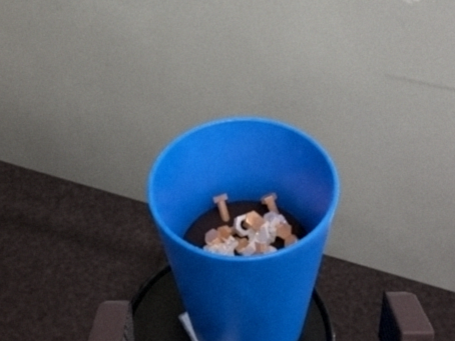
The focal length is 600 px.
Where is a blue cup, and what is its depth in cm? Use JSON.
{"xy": [281, 159], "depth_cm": 21.9}
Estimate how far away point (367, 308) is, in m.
0.358
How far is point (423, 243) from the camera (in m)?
0.732
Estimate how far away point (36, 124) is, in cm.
88.1
